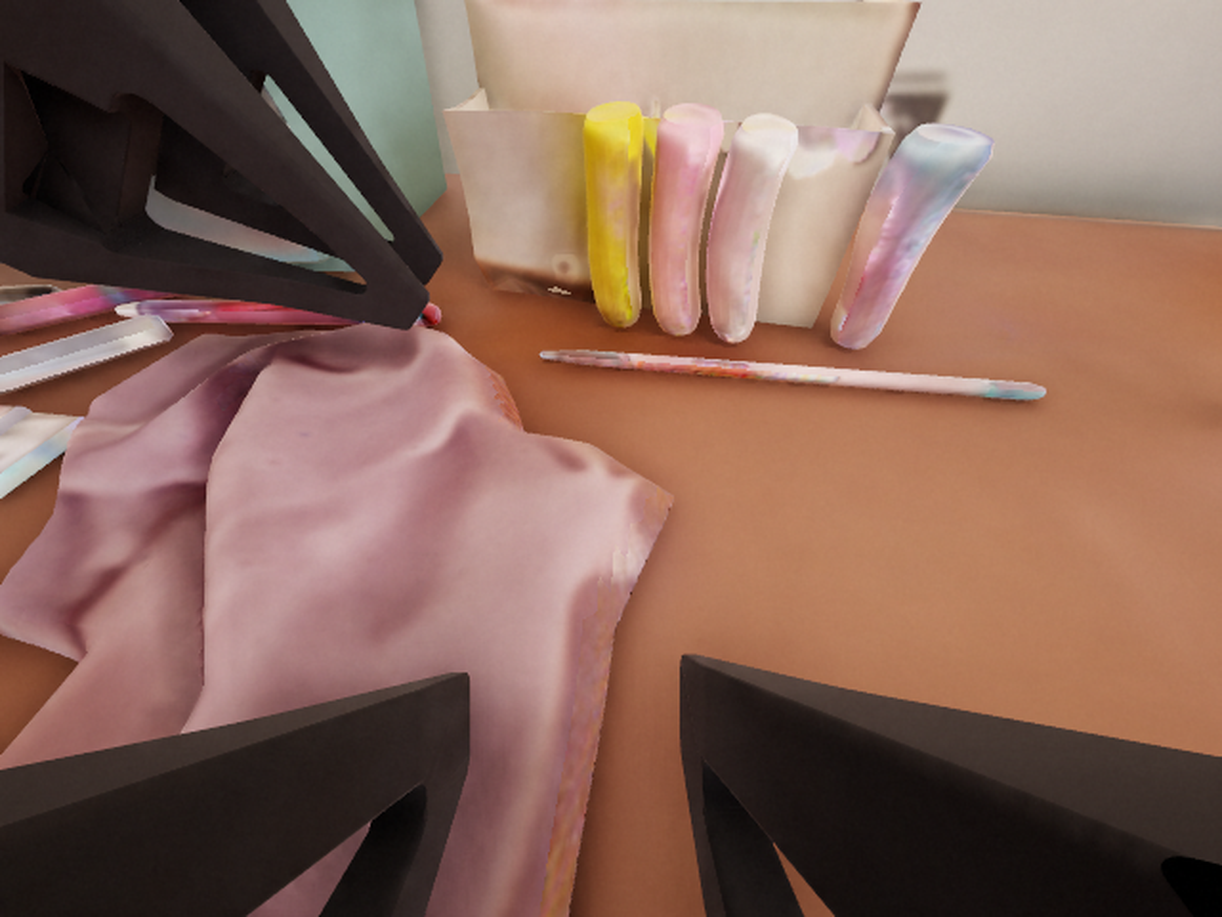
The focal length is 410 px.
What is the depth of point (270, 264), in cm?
10.8
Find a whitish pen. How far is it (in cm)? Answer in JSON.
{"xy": [83, 352], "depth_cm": 15.4}
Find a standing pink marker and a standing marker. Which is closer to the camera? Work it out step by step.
Standing pink marker: pixel (673, 270), depth ≈ 14.9 cm
Standing marker: pixel (925, 203), depth ≈ 11.9 cm
Depths: 11.9 < 14.9
Closer to the camera: standing marker
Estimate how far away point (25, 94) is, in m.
0.071
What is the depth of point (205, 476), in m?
0.113
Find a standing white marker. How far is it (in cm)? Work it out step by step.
Position in the image: (745, 193)
Edges: (712, 218), (767, 232)
Span in the image = √((767 - 712)² + (232 - 218)²) = 57 px
True span ≈ 1.8 cm
Depth = focal length × true span / span in the image = 410 × 1.8 / 57 = 12.9 cm
